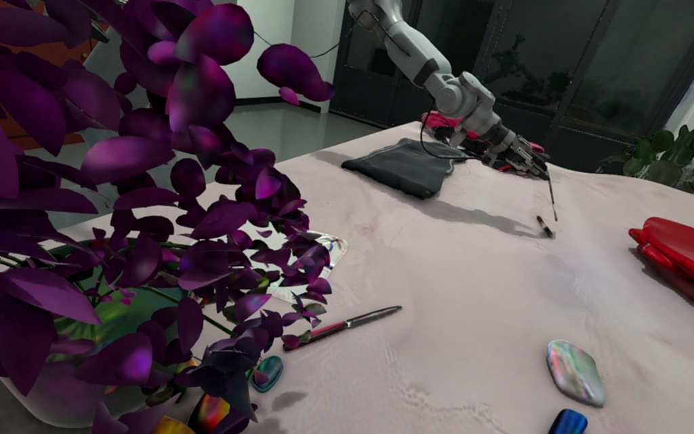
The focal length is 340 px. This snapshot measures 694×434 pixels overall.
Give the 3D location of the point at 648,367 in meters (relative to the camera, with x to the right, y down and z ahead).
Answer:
(0.455, 0.226, 0.507)

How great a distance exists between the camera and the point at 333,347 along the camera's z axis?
0.441 m

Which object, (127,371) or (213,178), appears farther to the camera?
(213,178)

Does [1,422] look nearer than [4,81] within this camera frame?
No

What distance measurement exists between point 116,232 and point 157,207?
48.0cm

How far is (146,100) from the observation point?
93.5 centimetres

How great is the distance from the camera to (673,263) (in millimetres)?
767

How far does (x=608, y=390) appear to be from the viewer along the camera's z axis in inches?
17.54

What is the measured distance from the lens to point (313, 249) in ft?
0.864

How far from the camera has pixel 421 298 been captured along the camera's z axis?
0.567 metres

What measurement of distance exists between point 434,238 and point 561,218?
0.558 metres

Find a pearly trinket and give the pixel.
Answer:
(577,376)

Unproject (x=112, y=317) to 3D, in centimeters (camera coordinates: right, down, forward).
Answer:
(-22.6, 9.6, 32.3)

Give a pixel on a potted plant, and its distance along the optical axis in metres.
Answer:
(678, 153), 2.037 metres

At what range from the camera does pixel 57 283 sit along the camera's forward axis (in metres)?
0.111

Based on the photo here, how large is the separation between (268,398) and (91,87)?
0.339 meters

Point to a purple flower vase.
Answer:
(130, 310)

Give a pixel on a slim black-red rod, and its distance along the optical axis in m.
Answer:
(324, 333), 0.449 m

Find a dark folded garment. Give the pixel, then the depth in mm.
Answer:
(417, 173), 1084 mm

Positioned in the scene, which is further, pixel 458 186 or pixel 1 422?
pixel 458 186

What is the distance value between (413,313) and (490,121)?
519 mm

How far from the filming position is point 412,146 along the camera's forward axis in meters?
1.354
